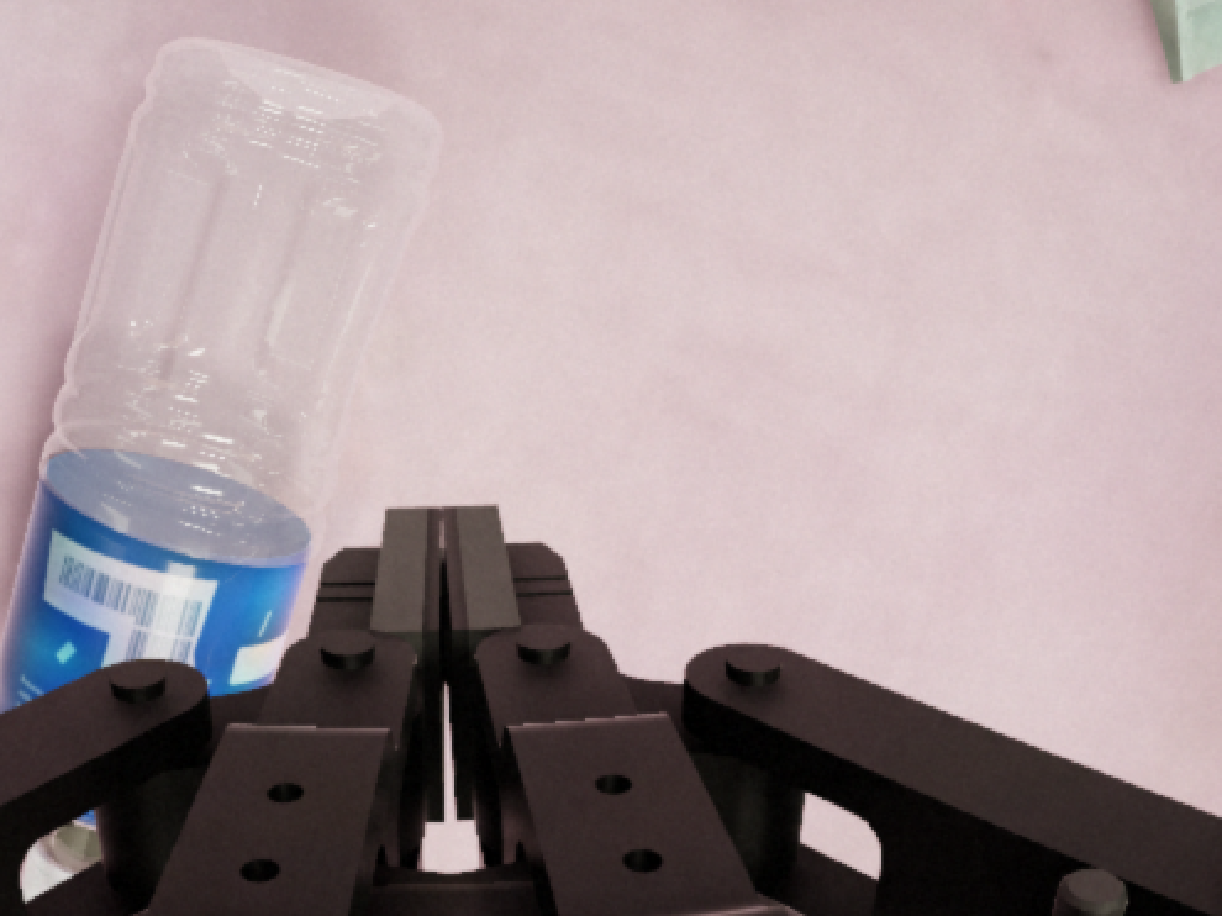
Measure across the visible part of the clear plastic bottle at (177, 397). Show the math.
Real span ≈ 6.1 cm
Opposite edges: (64, 366), (345, 445)
Span in the image = sqrt((345 - 64)^2 + (445 - 366)^2) = 292 px
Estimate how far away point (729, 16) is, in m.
0.300
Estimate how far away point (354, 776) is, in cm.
8.7
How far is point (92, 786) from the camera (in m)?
0.098
